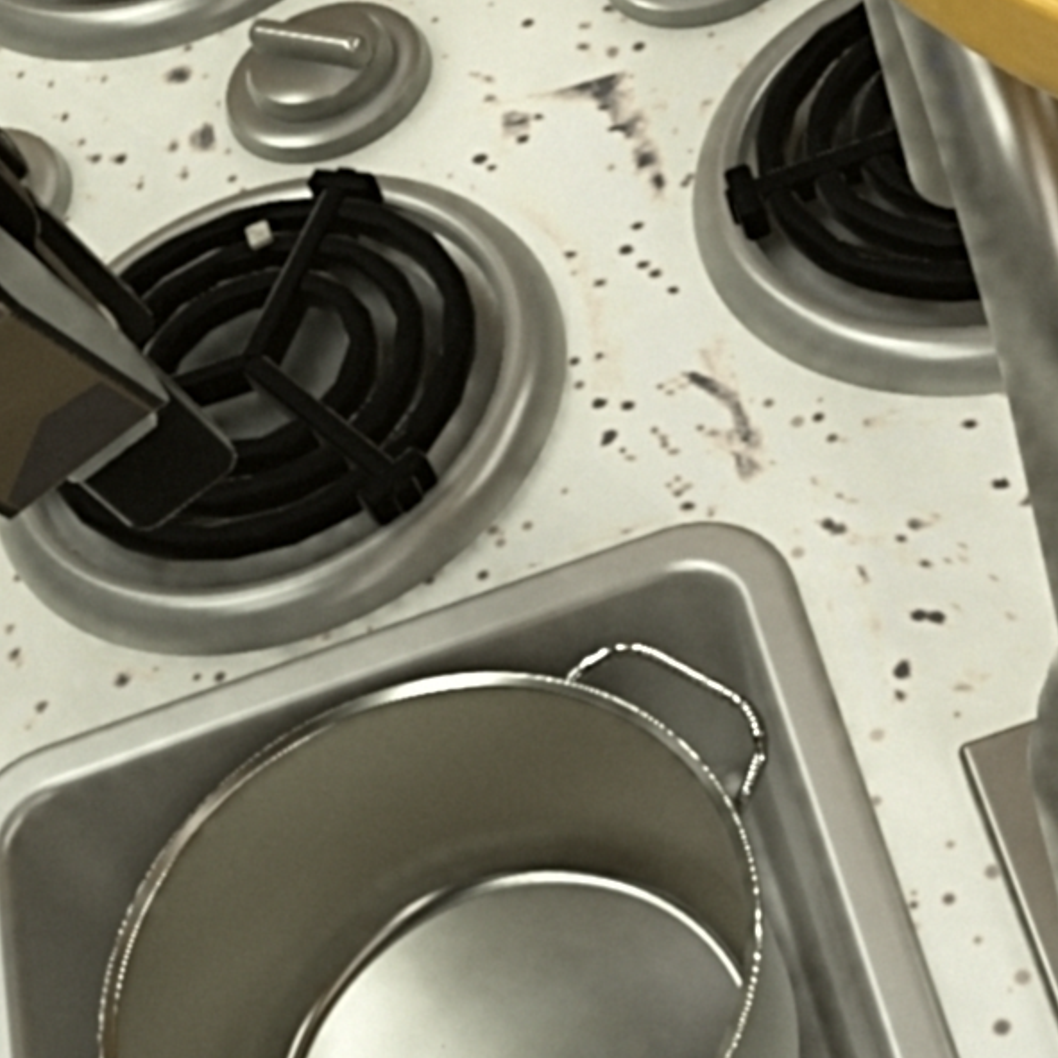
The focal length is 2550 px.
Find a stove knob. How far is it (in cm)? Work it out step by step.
Pixel: (353, 85)
Opposite edges: (223, 105), (433, 59)
Apparent span = sqrt((433 - 223)^2 + (105 - 59)^2) = 215 px
True span ≈ 5.3 cm
Distance from the camera = focal length * true span / apparent span = 2550 * 5.3 / 215 = 62.9 cm
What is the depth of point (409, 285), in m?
0.558
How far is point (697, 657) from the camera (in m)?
0.531
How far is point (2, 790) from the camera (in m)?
0.519
